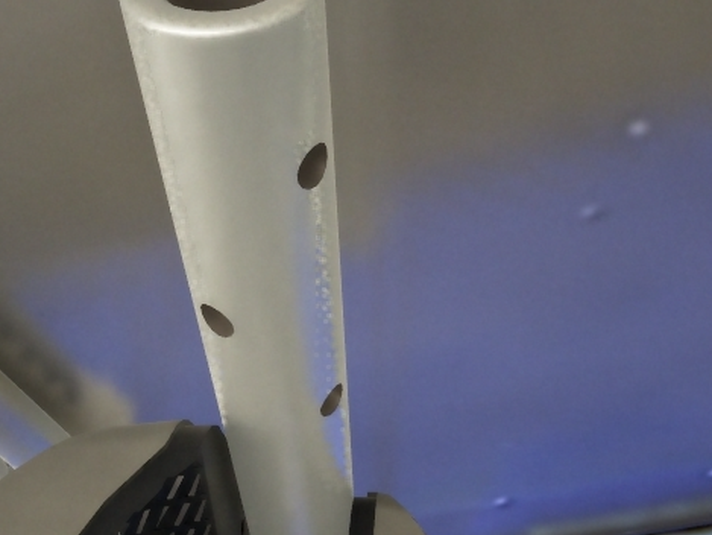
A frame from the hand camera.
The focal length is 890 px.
closer to camera (the spot at [389, 122] vs the spot at [670, 519])	the spot at [389, 122]
the silver rod at [237, 94]–the spot at [84, 196] distance	9.3 cm
the spot at [409, 379] depth	16.7 cm
the spot at [682, 376] behind the silver rod at [237, 94] (depth)	11.6 cm
lens-to-spot at [84, 196] distance	13.5 cm
estimated depth of the spot at [570, 386]	16.7 cm
the spot at [107, 298] distance from lens	15.2 cm
